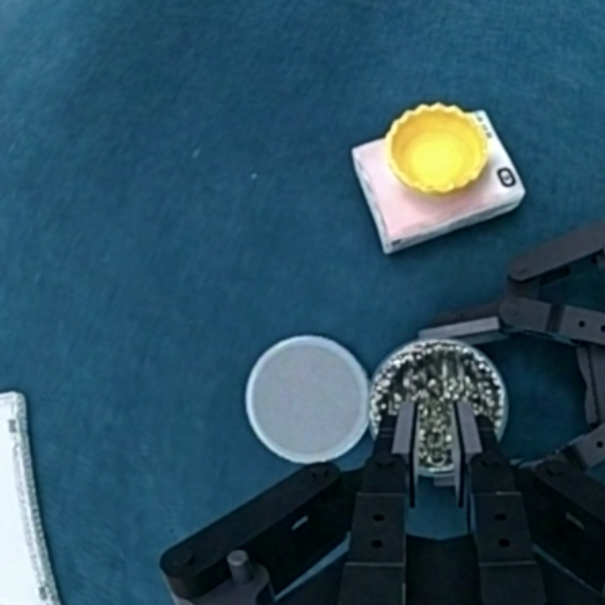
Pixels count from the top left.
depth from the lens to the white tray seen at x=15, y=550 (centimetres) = 25.7
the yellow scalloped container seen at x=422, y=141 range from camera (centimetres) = 22.8
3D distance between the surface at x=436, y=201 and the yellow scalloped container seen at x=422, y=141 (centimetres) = 3.3
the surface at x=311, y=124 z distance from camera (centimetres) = 28.0
